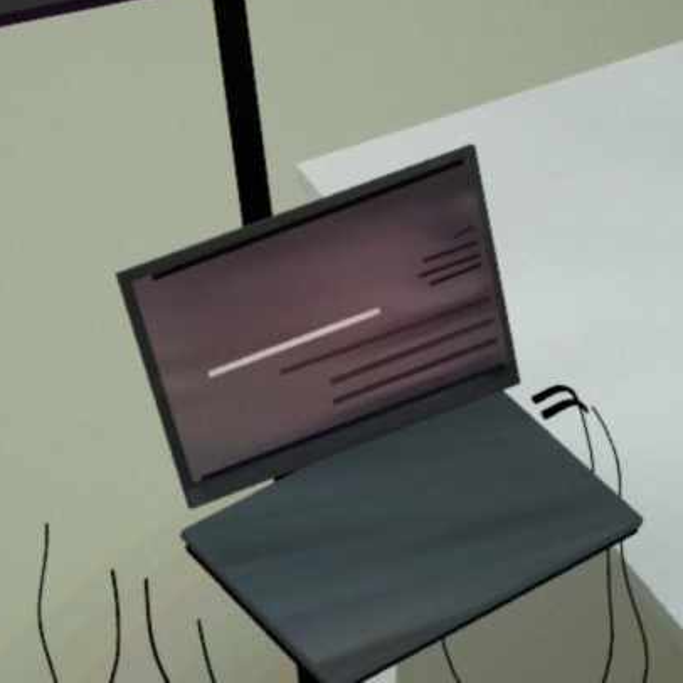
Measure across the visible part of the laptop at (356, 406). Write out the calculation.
Physical size: about 40.3 cm
Edges: (271, 217), (457, 630)
Size in pixels = sqrt((457 - 271)^2 + (630 - 217)^2) = 453 px
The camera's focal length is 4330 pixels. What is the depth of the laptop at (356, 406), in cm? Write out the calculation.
Depth = focal length * physical size / size in pixels = 4330 * 40.3 / 453 = 385.2 cm
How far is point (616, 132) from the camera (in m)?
4.670
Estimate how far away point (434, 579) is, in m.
3.799
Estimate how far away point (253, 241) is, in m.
3.843
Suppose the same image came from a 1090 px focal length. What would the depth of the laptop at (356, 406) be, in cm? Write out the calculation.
Depth = focal length * physical size / size in pixels = 1090 * 40.3 / 453 = 97.0 cm
